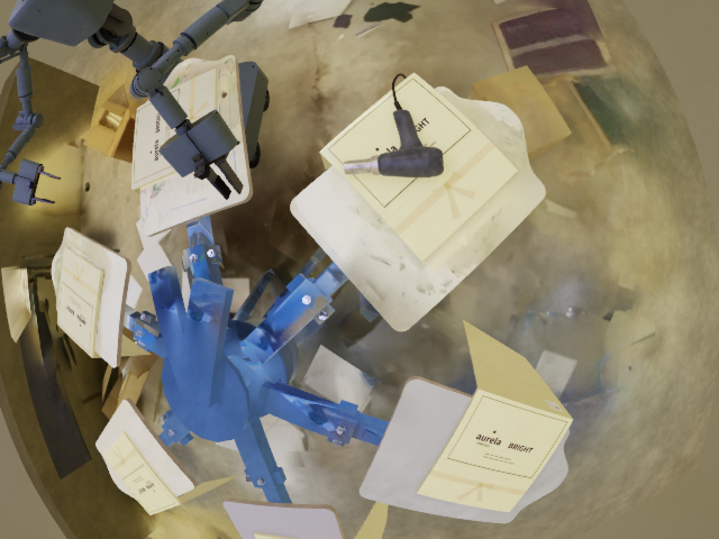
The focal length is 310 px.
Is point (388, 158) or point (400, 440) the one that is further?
point (400, 440)

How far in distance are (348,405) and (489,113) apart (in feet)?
2.54

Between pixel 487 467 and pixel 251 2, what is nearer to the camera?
pixel 251 2

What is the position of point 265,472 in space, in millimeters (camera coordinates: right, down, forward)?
(-266, 575, 730)

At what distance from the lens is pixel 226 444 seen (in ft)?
5.78

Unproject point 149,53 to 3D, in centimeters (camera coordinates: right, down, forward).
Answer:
(-80.6, -83.2, 80.4)

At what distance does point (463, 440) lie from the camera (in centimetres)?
63.6

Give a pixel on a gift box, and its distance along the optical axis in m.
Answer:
(72, 291), 0.814 m

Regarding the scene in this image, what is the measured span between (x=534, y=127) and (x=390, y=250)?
41.64 inches

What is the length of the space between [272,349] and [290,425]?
1240mm

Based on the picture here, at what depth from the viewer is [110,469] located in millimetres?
846

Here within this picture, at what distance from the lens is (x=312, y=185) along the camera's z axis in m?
0.69

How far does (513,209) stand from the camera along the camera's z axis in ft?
2.05

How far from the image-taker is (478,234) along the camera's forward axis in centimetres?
63.7

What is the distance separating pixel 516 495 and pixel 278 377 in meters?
0.74

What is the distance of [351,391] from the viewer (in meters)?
1.63

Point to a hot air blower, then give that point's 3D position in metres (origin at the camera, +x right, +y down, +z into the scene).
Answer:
(421, 163), at (0.122, -0.207, 0.577)

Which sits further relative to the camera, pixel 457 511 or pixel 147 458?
pixel 147 458

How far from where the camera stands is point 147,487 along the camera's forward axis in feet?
2.61
